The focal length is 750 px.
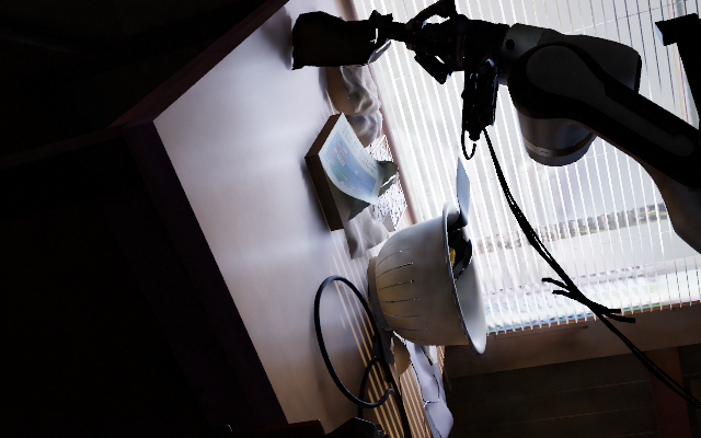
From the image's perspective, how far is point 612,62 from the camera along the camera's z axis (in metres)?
0.930

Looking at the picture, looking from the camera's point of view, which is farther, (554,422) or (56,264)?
(554,422)

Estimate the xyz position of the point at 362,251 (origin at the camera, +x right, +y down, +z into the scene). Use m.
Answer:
(0.019, 0.054, 1.238)

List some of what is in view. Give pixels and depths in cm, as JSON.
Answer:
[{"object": "paperback book", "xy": [341, 150], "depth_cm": 117.4}, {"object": "white colander bowl", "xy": [447, 309], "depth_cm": 117.6}, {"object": "coiled cable", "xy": [404, 422], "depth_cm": 125.9}, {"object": "crumpled paper", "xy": [309, 32], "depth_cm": 115.4}]

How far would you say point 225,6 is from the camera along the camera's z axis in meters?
1.495

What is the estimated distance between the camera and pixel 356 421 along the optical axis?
0.631 metres

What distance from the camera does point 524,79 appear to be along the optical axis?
860 mm

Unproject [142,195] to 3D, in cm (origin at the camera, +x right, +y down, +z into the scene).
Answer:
(-20.9, -2.4, 75.1)

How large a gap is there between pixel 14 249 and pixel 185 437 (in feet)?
2.428

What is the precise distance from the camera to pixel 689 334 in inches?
69.33

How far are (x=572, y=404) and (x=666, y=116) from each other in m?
1.290

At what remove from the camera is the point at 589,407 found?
1.931 m

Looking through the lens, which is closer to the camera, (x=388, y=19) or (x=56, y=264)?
(x=388, y=19)

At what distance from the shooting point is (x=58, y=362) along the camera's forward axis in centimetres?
159.1

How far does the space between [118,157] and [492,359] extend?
136.1 cm

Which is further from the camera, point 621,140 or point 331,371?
point 331,371

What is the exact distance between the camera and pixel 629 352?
1810 mm

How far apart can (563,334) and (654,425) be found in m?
0.380
